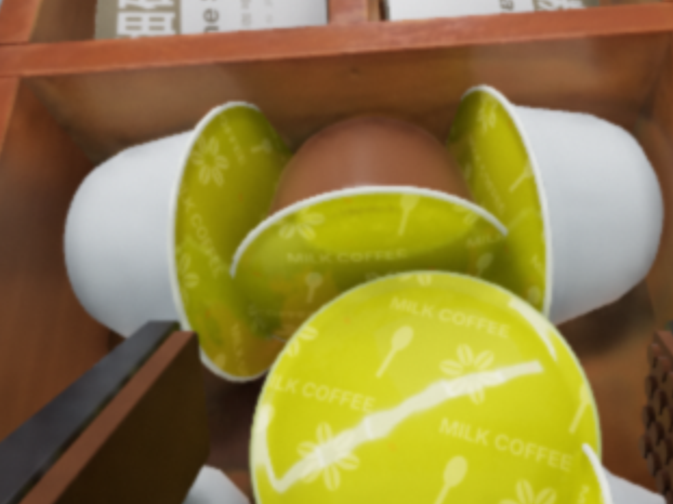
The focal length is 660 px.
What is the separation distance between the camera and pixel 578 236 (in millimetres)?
108

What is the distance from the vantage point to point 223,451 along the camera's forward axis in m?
0.14

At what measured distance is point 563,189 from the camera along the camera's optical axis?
10.7cm

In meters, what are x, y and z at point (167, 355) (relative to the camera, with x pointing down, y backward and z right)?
(0.013, -0.091, -0.020)

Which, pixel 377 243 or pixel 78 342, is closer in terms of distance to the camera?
pixel 377 243

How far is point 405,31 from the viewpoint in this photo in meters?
0.12

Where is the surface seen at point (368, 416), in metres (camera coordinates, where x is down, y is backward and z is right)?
(0.025, -0.103, 0.006)

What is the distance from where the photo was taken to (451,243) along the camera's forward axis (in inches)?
4.47

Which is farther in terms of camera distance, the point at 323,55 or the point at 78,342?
the point at 78,342

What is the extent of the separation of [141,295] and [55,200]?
3.3 centimetres

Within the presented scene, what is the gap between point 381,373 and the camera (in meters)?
0.10

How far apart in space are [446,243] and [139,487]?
0.06 meters

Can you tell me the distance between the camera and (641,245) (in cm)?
11.3

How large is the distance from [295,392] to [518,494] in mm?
37

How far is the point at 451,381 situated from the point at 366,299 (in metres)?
0.02

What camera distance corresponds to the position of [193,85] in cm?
13.0

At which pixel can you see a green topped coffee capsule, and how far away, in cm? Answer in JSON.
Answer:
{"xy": [423, 383], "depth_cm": 10.3}
